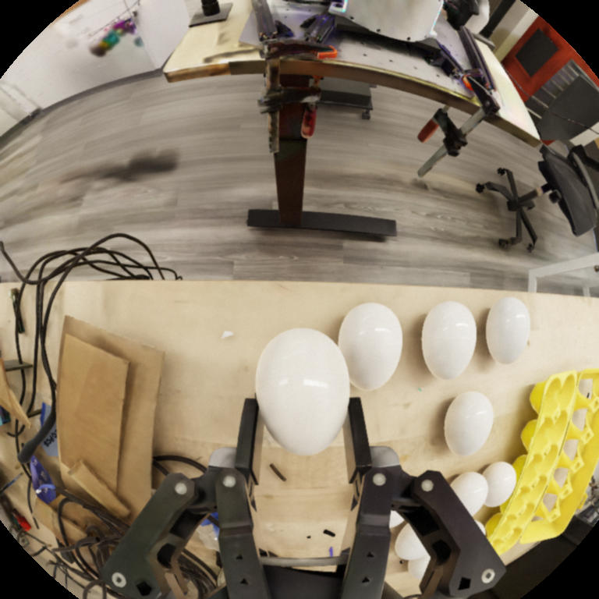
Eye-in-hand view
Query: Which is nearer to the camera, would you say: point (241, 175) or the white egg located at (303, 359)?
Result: the white egg located at (303, 359)
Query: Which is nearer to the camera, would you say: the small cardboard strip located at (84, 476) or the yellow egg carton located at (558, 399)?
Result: the small cardboard strip
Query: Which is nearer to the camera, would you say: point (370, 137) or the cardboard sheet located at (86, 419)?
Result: the cardboard sheet located at (86, 419)
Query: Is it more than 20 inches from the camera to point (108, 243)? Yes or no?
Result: yes
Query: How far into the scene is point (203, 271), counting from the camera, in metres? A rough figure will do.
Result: 1.12 metres
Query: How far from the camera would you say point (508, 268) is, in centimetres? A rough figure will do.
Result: 120 centimetres
